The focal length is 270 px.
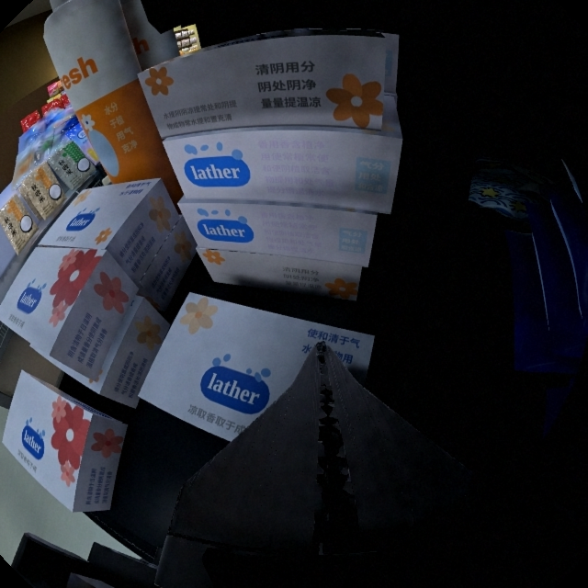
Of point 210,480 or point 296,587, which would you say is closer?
point 296,587

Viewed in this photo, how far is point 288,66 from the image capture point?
0.220 feet

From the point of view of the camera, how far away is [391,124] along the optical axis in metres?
0.084

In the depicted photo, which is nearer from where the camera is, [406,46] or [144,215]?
[144,215]

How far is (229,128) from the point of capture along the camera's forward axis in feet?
0.302

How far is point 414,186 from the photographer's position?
224 millimetres

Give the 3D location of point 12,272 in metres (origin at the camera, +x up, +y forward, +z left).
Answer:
(0.106, 0.809, 1.382)

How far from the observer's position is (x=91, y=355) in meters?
0.108

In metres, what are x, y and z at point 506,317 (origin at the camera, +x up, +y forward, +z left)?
(-0.016, 0.144, -0.144)

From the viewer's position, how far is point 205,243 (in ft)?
0.487

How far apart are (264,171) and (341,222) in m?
0.040

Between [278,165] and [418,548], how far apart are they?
0.367 ft

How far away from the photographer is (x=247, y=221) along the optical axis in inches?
4.99

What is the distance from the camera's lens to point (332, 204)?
0.358 ft

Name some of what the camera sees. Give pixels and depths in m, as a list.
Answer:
- white soap box (332, 170): 0.095 m

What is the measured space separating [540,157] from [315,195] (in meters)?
0.350

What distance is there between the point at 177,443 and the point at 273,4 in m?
0.387

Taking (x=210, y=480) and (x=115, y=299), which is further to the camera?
(x=115, y=299)
